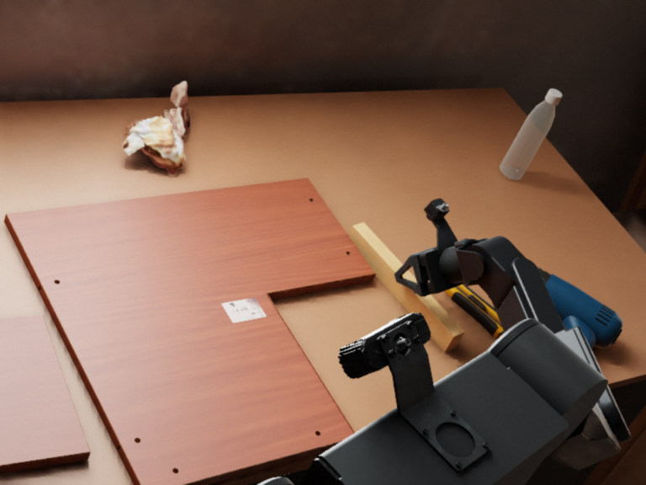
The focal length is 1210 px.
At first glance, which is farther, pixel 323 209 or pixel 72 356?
pixel 323 209

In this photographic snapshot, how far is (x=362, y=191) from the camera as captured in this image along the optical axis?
2.145 metres

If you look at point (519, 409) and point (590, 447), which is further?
point (590, 447)

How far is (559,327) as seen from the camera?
1696 millimetres

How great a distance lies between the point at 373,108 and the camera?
2.350 m

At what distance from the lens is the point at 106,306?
171.4 centimetres

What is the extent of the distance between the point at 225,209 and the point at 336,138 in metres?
0.363

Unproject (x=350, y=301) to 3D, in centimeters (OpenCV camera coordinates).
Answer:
(4.4, 9.3, 192.5)

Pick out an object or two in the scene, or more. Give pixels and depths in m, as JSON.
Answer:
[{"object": "crumpled paper", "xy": [162, 150], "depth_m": 1.974}, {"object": "small clear bottle", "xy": [520, 159], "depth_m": 2.294}]

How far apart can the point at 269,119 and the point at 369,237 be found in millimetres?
349

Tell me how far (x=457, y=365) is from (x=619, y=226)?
616mm

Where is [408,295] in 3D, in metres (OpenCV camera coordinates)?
(0.138, 0.085, 1.941)

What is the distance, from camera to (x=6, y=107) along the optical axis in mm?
1983

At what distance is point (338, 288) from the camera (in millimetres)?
1937

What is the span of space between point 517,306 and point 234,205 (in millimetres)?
511

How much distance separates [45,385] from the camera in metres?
1.578

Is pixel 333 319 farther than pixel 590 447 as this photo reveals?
Yes

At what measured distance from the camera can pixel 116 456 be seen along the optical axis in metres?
1.557
